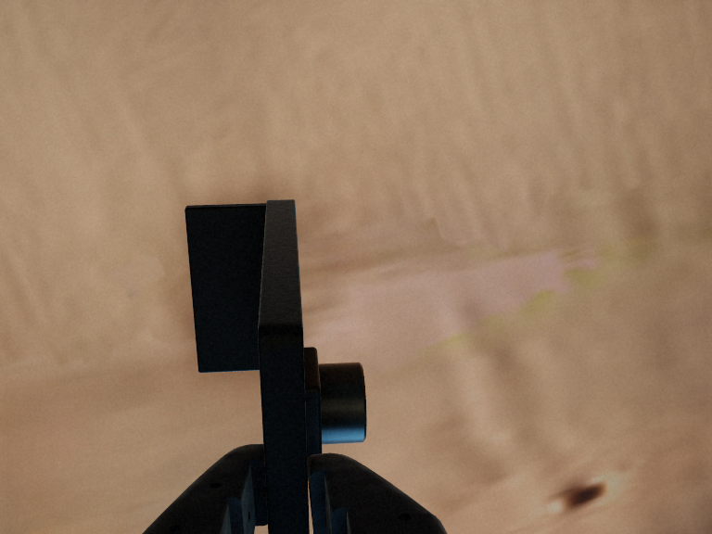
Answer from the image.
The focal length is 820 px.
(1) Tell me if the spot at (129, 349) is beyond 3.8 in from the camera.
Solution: yes
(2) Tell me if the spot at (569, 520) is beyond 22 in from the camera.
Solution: no
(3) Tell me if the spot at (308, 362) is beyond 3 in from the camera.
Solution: yes
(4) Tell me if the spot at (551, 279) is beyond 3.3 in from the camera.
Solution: yes
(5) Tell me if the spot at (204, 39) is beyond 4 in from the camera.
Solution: yes
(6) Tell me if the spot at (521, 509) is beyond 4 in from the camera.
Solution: yes
